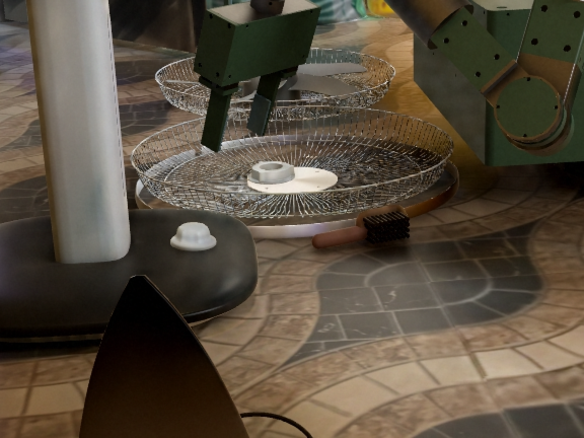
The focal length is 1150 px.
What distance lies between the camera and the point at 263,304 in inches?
46.78

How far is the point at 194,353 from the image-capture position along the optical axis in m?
0.62

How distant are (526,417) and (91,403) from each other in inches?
17.80

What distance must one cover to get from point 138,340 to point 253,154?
1.12m

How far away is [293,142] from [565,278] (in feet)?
2.09

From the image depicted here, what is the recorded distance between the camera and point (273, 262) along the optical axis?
130.2 centimetres

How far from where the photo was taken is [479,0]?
1.42 metres

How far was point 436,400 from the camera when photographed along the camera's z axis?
98.0 cm

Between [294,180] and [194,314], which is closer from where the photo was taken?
[194,314]

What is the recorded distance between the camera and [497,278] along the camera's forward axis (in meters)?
1.23

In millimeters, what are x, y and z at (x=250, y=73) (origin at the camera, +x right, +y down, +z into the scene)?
(-44, -157, 1242)

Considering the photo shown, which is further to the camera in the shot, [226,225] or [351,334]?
[226,225]

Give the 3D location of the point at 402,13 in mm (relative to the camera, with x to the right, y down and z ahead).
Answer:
(109, -204, 1143)

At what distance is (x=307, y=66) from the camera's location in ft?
6.89

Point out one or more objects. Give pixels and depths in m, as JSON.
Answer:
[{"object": "black cord", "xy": [307, 435], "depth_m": 0.905}, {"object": "white wire fan cage", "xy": [310, 97], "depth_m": 2.051}, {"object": "white plastic round cap", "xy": [200, 236], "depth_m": 1.234}]

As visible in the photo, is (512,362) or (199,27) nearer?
(512,362)

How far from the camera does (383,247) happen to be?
4.372 feet

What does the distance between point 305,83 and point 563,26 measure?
0.90 m
